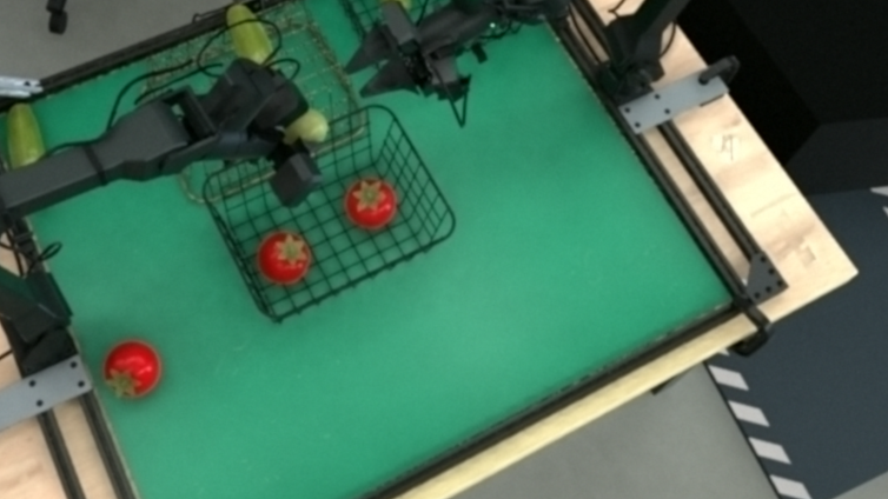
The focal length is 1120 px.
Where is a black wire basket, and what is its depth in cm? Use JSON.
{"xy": [353, 281], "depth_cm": 142.3}
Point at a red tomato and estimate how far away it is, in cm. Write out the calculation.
Pixel: (130, 359)
Opposite edges: (130, 340), (133, 396)
Size in the image = √((133 − 130)² + (396 − 340)²) = 56 px
Real size ≈ 7.1 cm
Distance from the camera = focal length × real size / size in the image = 1120 × 7.1 / 56 = 142.0 cm
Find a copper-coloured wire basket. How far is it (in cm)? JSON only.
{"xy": [320, 45], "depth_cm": 172.4}
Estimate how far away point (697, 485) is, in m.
2.19
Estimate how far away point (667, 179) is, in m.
1.65
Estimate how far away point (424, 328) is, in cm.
152.8
